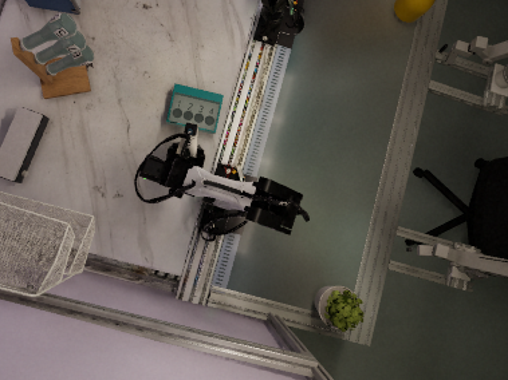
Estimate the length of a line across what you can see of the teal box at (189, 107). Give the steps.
Actual size ~ 14.6 cm
Edges: (170, 103), (219, 114)
Size in the image = sqrt((219 - 170)**2 + (114 - 103)**2) = 50 px
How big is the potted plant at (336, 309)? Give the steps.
Actual size ~ 12.5 cm
Edges: (316, 309), (360, 309)
Size in the image = 360 - 316 = 44 px
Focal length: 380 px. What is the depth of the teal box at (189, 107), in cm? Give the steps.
Distance = focal length * actual size / size in the image = 380 * 14.6 / 50 = 111.0 cm
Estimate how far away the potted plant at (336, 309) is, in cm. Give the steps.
Distance = focal length * actual size / size in the image = 380 * 12.5 / 44 = 108.0 cm
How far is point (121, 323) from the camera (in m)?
0.71
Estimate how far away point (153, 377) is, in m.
0.55
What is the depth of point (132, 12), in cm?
115.6
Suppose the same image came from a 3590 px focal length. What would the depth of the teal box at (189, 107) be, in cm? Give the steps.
Distance = focal length * actual size / size in the image = 3590 * 14.6 / 50 = 1048.3 cm
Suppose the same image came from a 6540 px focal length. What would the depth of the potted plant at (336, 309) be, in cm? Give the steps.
Distance = focal length * actual size / size in the image = 6540 * 12.5 / 44 = 1858.0 cm
